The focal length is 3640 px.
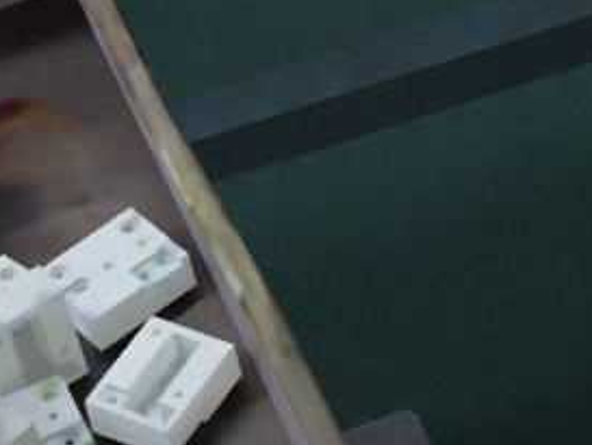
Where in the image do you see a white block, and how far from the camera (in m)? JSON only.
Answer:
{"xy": [133, 391], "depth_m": 0.995}

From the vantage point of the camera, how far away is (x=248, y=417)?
996 mm

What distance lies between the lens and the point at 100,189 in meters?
1.065

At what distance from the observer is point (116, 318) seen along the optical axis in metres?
1.018

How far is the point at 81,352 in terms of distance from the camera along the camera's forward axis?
3.313 ft

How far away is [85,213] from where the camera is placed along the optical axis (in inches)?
41.72

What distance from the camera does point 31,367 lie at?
1.015 m

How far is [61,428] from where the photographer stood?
38.88 inches

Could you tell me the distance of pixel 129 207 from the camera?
105.9cm

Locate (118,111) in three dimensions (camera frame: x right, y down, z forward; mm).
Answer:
(-53, -33, 1087)
